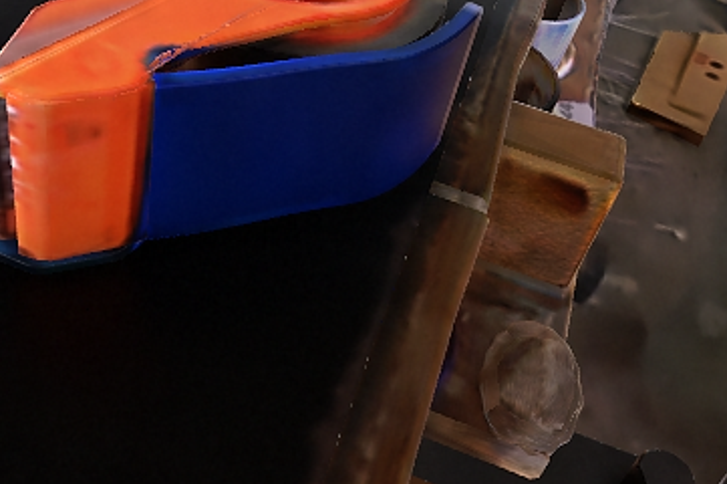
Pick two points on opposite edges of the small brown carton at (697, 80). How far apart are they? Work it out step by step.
True span ≈ 16.9 cm
Edge pixels: (650, 58), (724, 93)
Apparent span = √((724 - 650)² + (93 - 58)²) = 82 px
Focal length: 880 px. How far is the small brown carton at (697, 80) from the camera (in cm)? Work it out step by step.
Distance from the camera = focal length × true span / apparent span = 880 × 16.9 / 82 = 181.4 cm
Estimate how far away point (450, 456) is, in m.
0.826
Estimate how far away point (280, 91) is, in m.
0.244
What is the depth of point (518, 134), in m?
0.410
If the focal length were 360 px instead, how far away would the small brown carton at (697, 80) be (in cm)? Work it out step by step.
Distance from the camera = focal length × true span / apparent span = 360 × 16.9 / 82 = 74.2 cm
